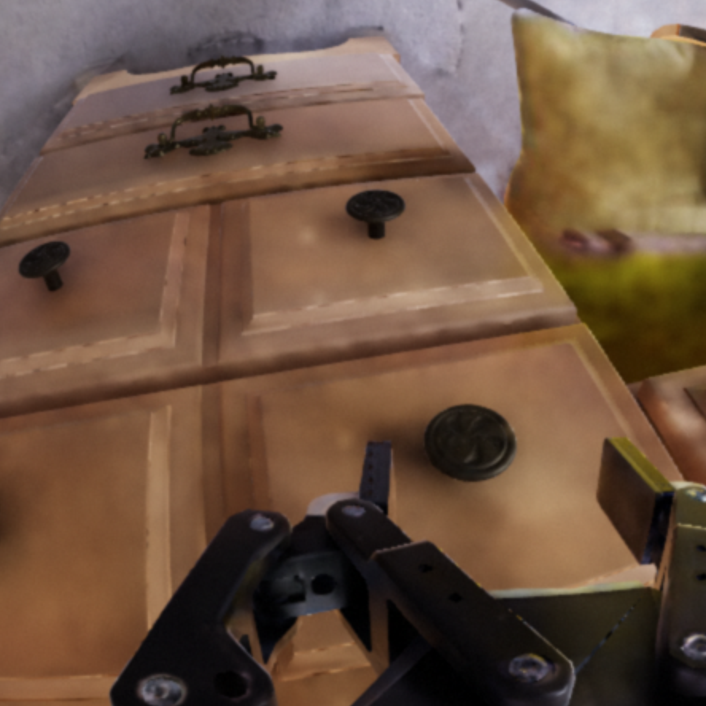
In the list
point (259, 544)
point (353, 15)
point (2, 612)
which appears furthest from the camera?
point (353, 15)

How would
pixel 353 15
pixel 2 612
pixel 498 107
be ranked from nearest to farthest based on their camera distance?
pixel 2 612, pixel 353 15, pixel 498 107

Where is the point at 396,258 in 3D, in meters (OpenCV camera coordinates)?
(0.022, -0.049, 0.293)

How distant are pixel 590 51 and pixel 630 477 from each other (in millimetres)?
250

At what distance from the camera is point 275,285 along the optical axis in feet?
0.92

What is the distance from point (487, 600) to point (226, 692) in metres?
0.04

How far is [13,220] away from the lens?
14.16 inches

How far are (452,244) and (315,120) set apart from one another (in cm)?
20.1

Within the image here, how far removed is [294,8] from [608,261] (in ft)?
1.75

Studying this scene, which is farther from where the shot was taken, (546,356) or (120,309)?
(120,309)

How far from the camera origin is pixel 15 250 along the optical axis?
329mm

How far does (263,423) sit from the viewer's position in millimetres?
221

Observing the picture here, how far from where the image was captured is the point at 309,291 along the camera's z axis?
0.907 ft

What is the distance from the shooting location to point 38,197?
37.5 centimetres

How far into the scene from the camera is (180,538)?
193mm

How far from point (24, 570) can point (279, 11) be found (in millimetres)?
687

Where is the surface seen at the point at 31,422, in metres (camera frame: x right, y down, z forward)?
(-0.148, 0.030, 0.236)

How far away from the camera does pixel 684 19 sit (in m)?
0.69

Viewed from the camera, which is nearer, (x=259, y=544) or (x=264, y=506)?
(x=259, y=544)

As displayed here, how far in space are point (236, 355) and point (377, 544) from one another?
0.17 meters

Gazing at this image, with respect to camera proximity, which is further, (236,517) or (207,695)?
(236,517)

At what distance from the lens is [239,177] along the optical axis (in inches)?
14.69

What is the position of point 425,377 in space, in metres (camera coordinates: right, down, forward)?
(0.029, 0.010, 0.234)
